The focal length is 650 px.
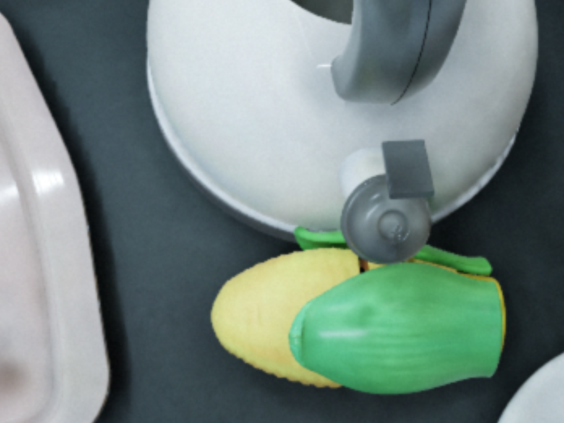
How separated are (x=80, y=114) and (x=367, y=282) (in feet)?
0.385

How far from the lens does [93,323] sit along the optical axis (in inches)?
7.36

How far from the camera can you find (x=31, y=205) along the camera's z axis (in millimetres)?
204

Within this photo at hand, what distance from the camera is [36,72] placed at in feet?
0.745

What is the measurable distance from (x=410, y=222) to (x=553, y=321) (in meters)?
0.088

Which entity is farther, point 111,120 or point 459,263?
point 111,120

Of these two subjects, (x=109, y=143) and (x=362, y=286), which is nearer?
(x=362, y=286)

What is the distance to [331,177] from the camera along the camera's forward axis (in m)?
0.169

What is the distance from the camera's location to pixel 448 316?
161mm

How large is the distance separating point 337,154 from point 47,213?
0.090m

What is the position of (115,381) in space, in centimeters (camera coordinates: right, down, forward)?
(-4.8, 4.9, 19.4)

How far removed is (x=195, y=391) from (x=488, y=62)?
0.123m

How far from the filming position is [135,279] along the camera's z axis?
204 millimetres

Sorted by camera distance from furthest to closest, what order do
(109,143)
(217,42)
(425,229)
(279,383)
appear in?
(109,143), (279,383), (217,42), (425,229)

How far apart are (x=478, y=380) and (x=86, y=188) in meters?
0.136

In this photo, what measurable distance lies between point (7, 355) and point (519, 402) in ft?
0.481

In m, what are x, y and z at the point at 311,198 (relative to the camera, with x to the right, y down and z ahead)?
(0.008, -0.003, 0.176)

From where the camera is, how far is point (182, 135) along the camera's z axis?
19.0cm

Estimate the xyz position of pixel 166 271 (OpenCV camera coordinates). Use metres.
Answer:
(-0.035, 0.019, 0.204)

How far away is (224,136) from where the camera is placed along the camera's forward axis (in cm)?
17.3

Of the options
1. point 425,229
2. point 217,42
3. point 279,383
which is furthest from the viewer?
point 279,383

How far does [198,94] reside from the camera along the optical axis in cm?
17.2

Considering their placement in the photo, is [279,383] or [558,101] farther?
[558,101]
